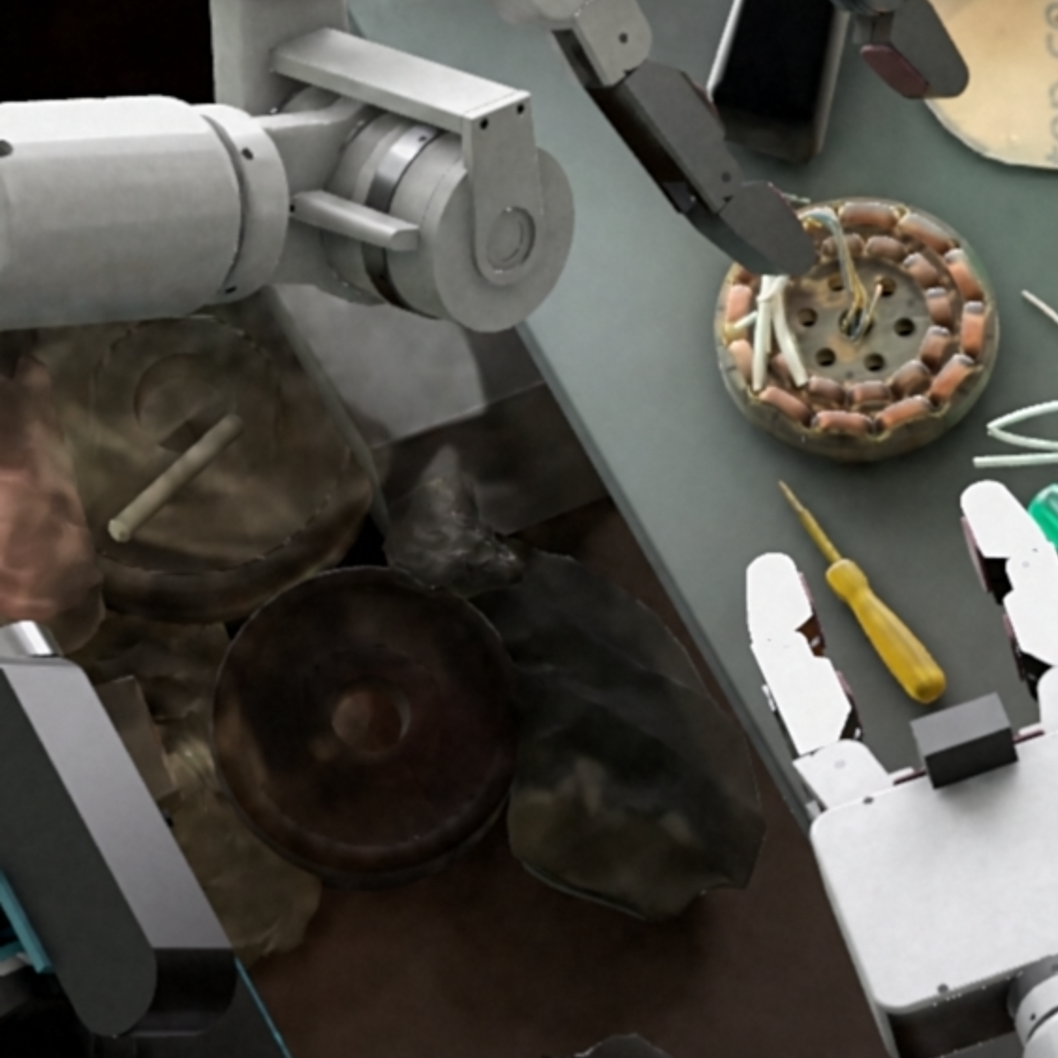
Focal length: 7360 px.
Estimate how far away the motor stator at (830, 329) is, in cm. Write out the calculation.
True span: about 13.4 cm
Opposite edges: (714, 329), (997, 329)
Span in the image = 997 - 714 = 283 px
Depth = focal length * true span / span in the image = 7360 * 13.4 / 283 = 348.5 cm
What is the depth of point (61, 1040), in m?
2.676
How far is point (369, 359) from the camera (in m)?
4.167
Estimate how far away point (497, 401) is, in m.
4.153
